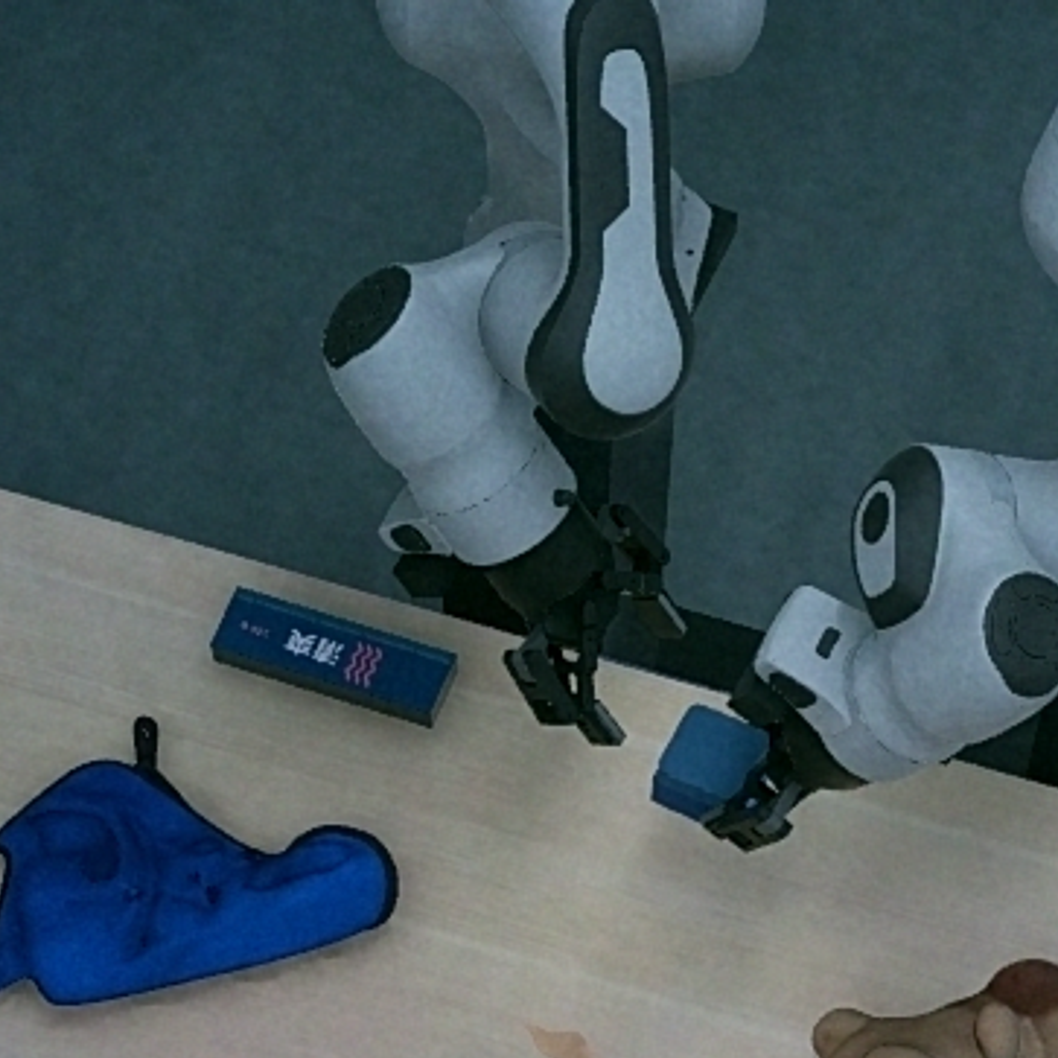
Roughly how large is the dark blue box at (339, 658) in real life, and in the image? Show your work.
Physical span ≈ 16.5 cm
Opposite edges: (221, 622), (448, 692)
Span in pixels = √((448 − 221)² + (692 − 622)²) = 238 px
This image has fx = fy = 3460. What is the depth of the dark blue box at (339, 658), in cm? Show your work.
Distance from the camera = focal length × physical span / span in pixels = 3460 × 16.5 / 238 = 239.9 cm
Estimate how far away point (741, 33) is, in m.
2.285
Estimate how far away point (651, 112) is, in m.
1.967
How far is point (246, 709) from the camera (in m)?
2.387
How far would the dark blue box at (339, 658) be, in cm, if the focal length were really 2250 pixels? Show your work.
Distance from the camera = focal length × physical span / span in pixels = 2250 × 16.5 / 238 = 156.0 cm
